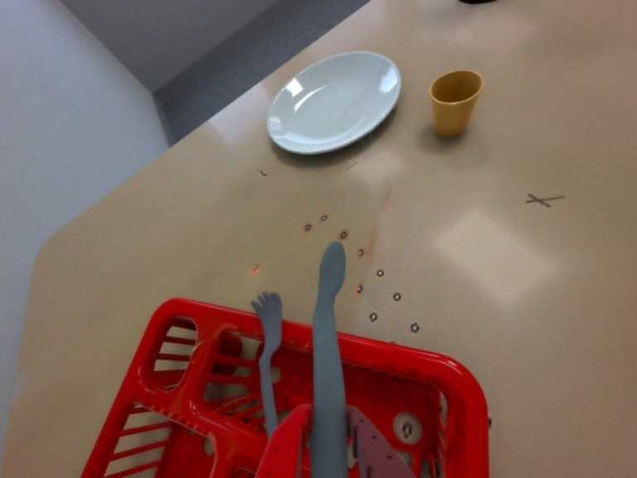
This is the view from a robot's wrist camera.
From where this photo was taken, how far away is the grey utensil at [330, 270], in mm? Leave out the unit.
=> 143
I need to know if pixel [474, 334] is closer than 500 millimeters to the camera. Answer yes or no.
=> Yes
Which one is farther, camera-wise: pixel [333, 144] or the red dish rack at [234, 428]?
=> pixel [333, 144]
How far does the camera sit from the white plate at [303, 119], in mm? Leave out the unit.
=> 390
